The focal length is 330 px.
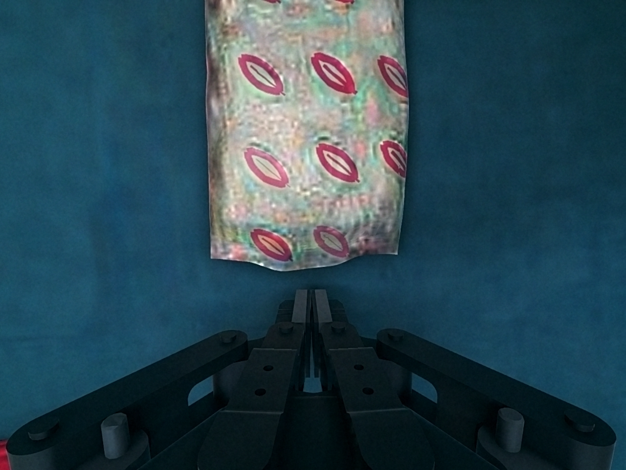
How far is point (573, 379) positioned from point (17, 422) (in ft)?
0.94

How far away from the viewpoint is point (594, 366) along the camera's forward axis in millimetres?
172

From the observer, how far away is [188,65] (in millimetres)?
162

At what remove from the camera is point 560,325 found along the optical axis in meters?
0.17

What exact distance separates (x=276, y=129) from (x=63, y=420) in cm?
11.9

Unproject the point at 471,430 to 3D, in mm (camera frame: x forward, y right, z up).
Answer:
(83, 40, -49)

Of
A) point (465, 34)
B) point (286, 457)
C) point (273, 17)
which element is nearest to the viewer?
point (286, 457)

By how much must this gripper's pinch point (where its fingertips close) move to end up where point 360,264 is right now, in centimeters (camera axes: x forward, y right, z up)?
(1.7, 2.5, 2.2)

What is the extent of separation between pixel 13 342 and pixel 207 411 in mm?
137

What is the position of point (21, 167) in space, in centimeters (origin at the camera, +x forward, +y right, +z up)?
(16.4, -14.3, 3.3)

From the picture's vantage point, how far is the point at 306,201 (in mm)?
146

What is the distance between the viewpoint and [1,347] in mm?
169

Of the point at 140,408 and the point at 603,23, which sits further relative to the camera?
the point at 603,23

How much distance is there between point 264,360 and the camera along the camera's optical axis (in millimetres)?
85

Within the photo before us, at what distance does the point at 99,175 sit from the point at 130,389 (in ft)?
0.40

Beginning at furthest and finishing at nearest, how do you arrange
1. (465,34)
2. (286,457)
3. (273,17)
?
(465,34)
(273,17)
(286,457)

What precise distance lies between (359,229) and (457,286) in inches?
2.43

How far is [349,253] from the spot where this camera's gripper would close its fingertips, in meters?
0.03

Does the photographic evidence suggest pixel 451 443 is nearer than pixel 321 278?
Yes

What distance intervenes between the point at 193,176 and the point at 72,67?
78mm

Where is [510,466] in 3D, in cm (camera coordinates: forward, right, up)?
(6.9, 4.1, -4.8)

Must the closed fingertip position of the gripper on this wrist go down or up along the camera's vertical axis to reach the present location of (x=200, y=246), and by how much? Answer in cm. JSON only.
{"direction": "up", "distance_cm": 3.0}

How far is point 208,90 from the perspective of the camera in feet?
0.48

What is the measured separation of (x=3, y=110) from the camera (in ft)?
0.53

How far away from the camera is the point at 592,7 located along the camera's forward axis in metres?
0.16

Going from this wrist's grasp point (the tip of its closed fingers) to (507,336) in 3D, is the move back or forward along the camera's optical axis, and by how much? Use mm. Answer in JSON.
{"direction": "forward", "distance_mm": 19}

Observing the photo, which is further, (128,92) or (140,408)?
(128,92)
